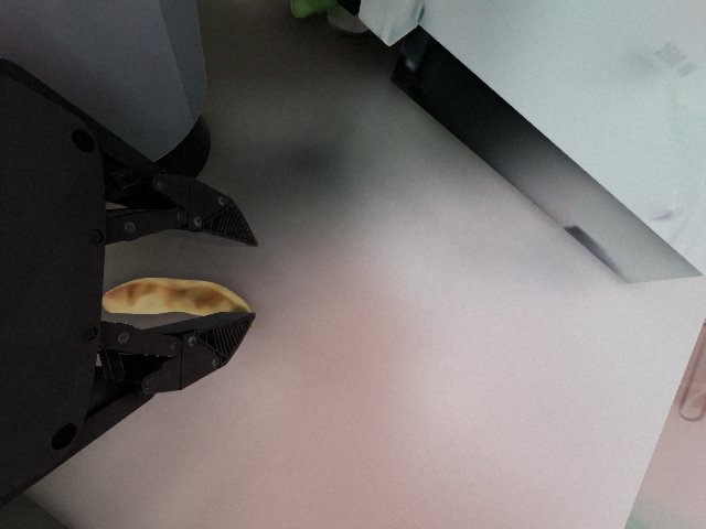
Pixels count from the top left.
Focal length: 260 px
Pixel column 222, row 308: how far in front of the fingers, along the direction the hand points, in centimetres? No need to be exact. 2 cm
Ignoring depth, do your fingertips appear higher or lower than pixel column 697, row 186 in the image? Lower
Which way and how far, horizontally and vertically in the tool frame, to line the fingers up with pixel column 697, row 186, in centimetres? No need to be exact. 34 cm to the right and 7 cm up
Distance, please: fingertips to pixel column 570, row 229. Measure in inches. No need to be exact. 15 in
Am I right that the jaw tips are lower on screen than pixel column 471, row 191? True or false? True
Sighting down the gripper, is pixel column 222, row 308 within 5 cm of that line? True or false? True
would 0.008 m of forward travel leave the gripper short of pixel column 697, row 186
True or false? True
